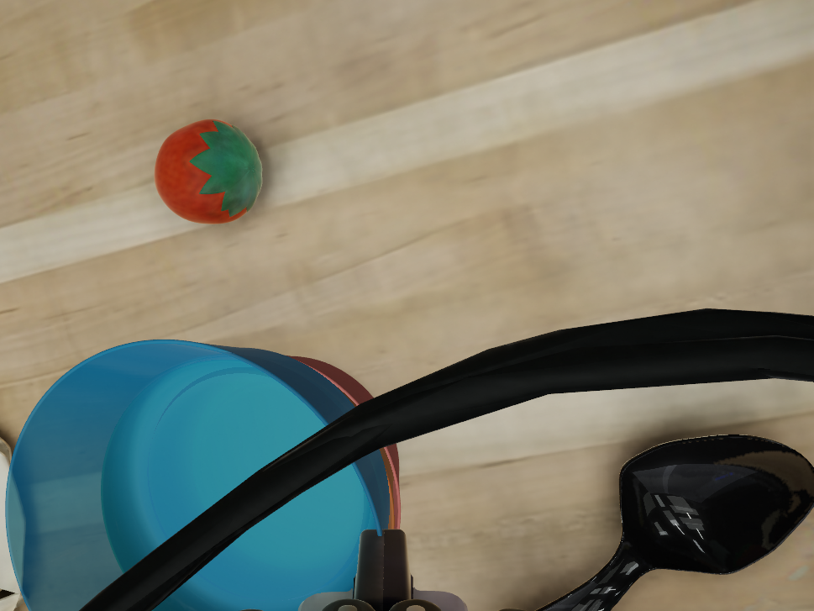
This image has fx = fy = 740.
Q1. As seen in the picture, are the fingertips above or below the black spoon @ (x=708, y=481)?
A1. below

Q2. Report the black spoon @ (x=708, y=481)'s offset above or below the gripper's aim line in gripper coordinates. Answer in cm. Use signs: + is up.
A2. -1.3

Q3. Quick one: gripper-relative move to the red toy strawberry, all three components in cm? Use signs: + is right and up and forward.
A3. [-6.9, 11.2, 11.0]

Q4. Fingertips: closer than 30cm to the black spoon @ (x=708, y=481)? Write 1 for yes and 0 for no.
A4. 1

